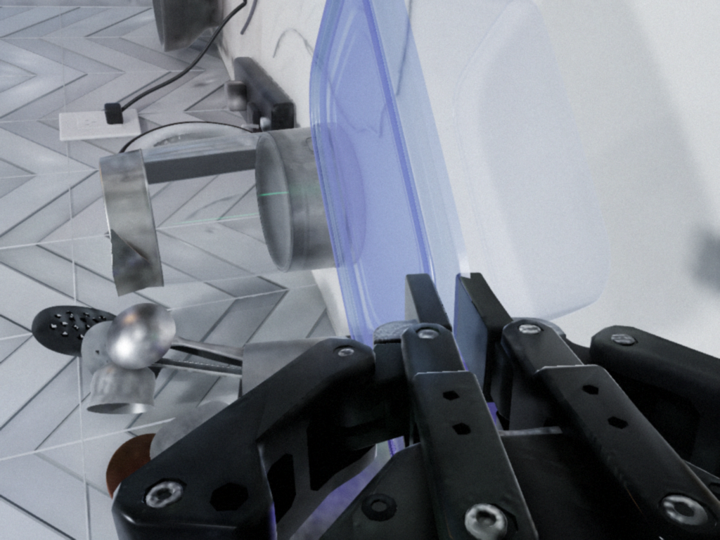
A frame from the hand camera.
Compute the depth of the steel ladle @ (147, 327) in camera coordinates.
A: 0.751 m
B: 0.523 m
B

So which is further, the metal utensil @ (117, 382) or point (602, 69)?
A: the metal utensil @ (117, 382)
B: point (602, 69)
A

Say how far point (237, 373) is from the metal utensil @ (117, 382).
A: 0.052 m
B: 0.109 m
B

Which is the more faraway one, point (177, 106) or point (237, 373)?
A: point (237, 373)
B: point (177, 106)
B

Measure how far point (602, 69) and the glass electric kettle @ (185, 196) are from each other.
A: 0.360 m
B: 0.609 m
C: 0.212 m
A

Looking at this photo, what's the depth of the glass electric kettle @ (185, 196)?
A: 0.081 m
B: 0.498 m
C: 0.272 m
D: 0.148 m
B

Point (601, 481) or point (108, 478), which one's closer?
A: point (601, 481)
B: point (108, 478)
A

